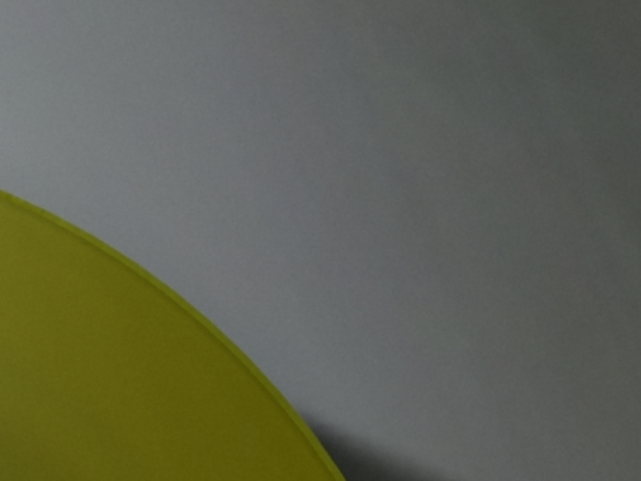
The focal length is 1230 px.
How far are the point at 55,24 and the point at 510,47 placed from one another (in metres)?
0.065

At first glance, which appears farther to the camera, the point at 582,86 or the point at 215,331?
the point at 582,86

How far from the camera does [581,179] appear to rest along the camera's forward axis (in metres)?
0.174

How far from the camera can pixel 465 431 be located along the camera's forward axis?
16.5cm

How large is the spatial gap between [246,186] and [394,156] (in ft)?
0.069

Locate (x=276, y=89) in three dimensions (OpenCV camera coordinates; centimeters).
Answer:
(-0.6, -2.1, 17.6)

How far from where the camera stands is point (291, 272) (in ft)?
0.557

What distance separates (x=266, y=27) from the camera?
0.178 metres

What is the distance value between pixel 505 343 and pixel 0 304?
0.275ft

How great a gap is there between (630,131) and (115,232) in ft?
0.243

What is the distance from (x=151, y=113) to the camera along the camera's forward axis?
0.572 ft

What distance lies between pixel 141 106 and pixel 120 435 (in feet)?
0.268

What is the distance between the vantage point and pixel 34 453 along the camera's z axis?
0.100m

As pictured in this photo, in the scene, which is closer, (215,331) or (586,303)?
(215,331)

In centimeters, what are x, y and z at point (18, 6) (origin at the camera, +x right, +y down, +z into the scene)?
(-4.3, -3.3, 17.7)

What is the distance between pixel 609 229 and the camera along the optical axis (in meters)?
0.172

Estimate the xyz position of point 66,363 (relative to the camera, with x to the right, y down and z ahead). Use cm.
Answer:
(-2.1, 1.0, 10.2)

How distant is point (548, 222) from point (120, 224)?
0.195 ft

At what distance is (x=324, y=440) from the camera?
16.5 centimetres

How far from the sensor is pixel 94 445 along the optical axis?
0.330ft

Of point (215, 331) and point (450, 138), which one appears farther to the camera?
point (450, 138)
